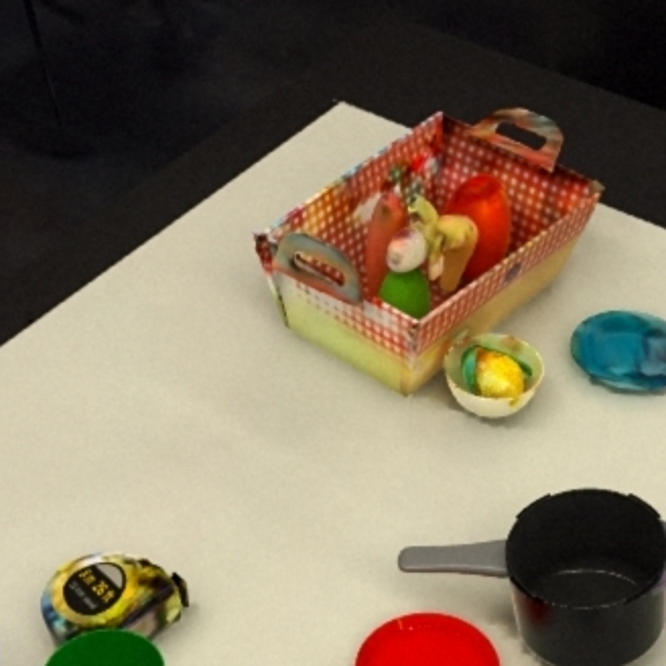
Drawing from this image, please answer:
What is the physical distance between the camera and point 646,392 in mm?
1300

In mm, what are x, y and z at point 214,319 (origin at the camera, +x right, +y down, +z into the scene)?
(-103, -11, 1388)

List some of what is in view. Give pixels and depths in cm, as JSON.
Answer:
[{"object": "blue toy plate", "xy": [620, 346], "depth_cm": 134.0}, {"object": "black pot", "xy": [581, 553], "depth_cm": 113.3}]

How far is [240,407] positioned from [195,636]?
0.795 ft

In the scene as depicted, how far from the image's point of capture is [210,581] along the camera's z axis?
3.787ft

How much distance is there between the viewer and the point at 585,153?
2959 millimetres

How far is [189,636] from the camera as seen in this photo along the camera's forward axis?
3.658ft

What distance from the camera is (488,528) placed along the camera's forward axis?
1.186 metres

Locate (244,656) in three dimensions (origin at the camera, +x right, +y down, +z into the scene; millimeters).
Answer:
(-62, 228, 1099)

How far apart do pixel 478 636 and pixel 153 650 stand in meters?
0.235

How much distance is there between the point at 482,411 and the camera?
126.1 centimetres

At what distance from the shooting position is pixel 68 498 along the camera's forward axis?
1225 mm

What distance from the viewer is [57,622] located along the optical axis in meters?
1.075
